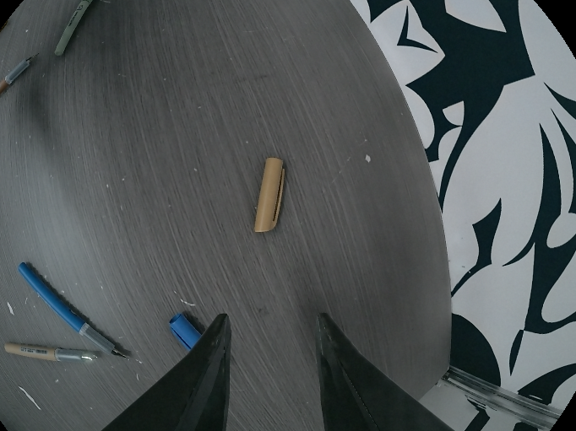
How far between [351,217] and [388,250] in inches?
2.40

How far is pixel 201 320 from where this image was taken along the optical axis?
0.162 metres

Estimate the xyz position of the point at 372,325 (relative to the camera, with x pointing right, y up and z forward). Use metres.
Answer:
(0.091, -0.117, 0.221)

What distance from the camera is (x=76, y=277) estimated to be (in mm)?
126

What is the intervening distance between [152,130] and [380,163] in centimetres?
21.8

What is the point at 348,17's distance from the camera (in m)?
0.239

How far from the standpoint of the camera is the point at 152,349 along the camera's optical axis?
145 millimetres

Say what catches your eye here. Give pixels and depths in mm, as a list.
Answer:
- tan pen cap (267, 202): 172 mm
- blue pen cap (179, 331): 143 mm

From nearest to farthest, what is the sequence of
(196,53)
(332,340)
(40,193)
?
(332,340) < (40,193) < (196,53)

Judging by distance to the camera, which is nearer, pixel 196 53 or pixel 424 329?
pixel 196 53

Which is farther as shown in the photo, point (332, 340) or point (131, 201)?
point (131, 201)

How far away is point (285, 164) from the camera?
19.2cm

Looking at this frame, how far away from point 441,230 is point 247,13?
1.171 ft

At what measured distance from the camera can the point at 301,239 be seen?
0.195 meters

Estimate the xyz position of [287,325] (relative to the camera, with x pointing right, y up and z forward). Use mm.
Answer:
(0, -95, 187)

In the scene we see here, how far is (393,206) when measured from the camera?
0.236 metres

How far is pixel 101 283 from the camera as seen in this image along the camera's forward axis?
0.440 feet

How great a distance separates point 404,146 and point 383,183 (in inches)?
2.59
